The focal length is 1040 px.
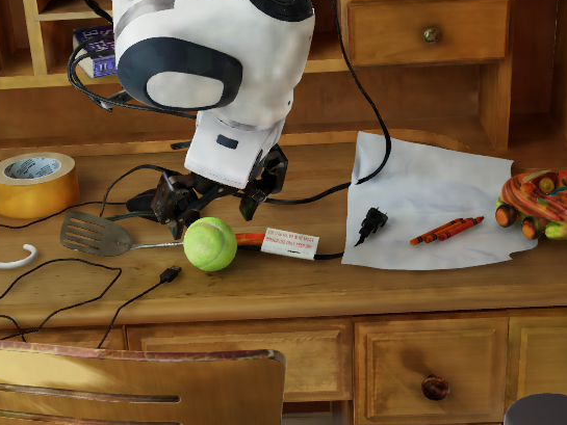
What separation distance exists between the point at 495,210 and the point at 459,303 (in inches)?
8.44

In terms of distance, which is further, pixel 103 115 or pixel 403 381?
pixel 103 115

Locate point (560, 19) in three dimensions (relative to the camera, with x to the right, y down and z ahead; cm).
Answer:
(39.6, -27.7, 150.6)

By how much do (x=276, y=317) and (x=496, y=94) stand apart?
19.64 inches

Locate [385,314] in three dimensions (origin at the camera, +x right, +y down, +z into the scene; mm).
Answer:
(117, 117, 1192)

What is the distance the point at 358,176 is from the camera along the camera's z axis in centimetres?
136.1

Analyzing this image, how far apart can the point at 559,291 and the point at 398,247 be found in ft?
0.639

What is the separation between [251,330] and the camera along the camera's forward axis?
1178mm

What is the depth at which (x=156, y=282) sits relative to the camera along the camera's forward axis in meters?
1.199

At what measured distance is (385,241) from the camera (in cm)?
125.5

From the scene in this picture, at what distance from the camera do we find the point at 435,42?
4.479 ft

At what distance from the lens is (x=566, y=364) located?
1.177 meters

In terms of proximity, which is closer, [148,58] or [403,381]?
[148,58]

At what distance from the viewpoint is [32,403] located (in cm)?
101.8

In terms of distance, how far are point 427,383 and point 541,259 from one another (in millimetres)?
200

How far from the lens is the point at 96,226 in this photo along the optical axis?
4.411ft

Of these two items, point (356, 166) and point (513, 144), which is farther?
point (513, 144)
